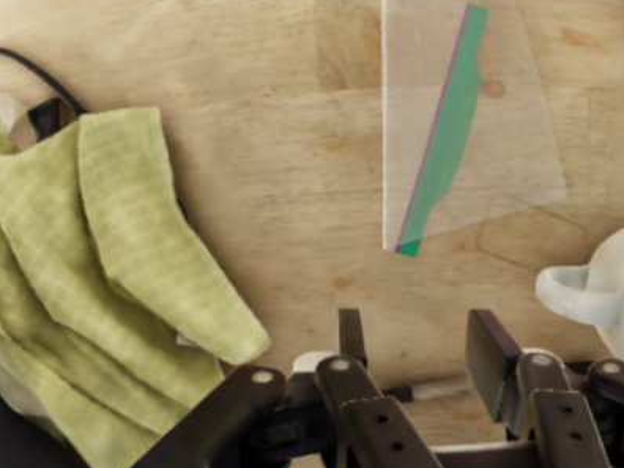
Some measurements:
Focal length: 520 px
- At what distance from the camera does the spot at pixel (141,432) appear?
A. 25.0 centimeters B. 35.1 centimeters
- B
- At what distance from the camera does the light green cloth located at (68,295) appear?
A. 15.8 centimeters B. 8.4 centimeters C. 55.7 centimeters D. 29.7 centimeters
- D
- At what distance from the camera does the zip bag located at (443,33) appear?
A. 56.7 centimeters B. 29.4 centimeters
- B
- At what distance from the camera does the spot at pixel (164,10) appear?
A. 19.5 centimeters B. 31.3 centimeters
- B
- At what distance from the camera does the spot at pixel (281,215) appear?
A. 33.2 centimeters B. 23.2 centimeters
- A
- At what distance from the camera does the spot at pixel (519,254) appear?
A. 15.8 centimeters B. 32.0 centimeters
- B
